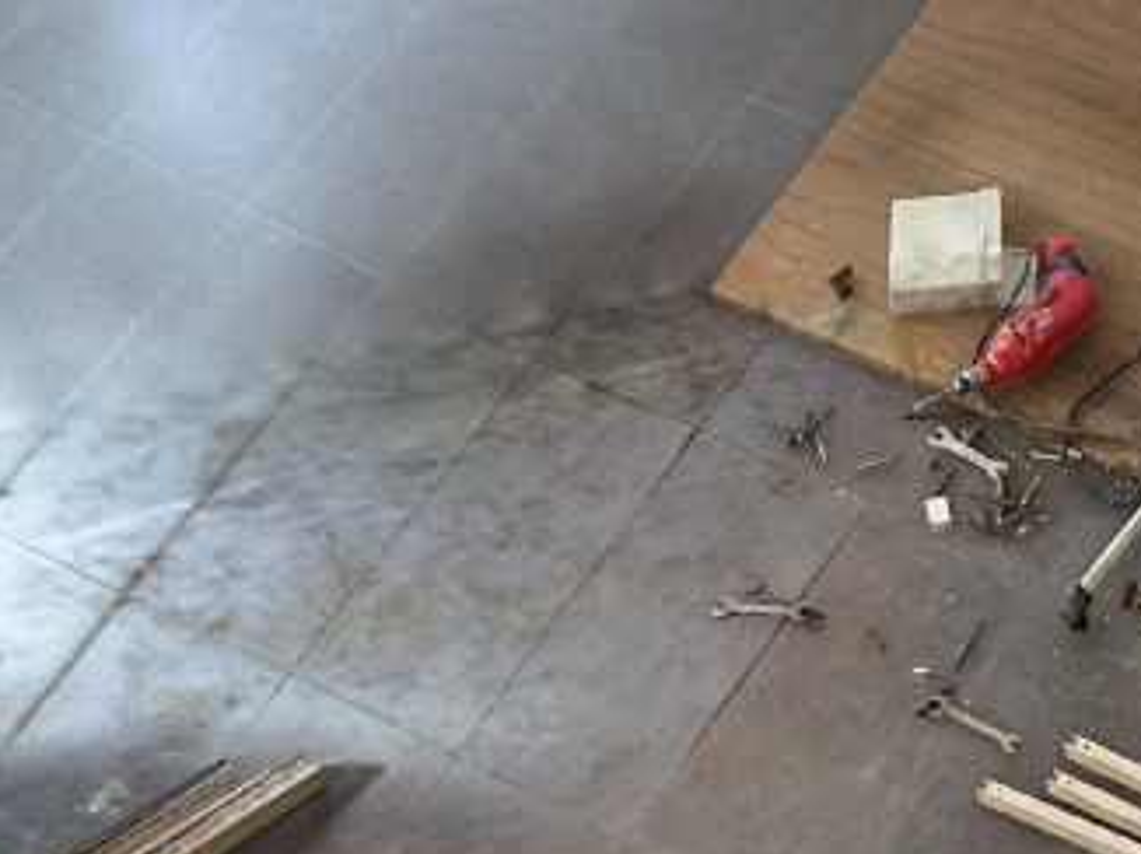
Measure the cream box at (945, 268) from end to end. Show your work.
Physical span ≈ 17.4 cm
Edges: (945, 196), (945, 311)
Span in pixels = 311 − 196 = 115 px
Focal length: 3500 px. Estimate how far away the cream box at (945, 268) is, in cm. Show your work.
Depth = focal length × physical span / span in pixels = 3500 × 17.4 / 115 = 529.6 cm
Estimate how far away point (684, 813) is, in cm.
473.6
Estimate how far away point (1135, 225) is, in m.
5.100
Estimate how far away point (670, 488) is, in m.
5.013
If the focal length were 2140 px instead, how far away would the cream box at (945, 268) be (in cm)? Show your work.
Depth = focal length × physical span / span in pixels = 2140 × 17.4 / 115 = 323.8 cm
